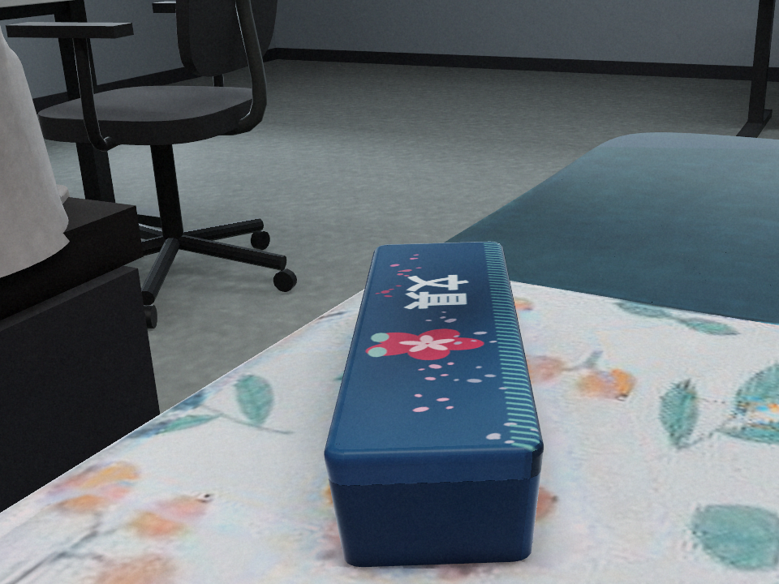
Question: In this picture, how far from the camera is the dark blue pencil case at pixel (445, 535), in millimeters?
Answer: ~242 mm.

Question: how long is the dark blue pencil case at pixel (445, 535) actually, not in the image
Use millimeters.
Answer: ~51 mm.

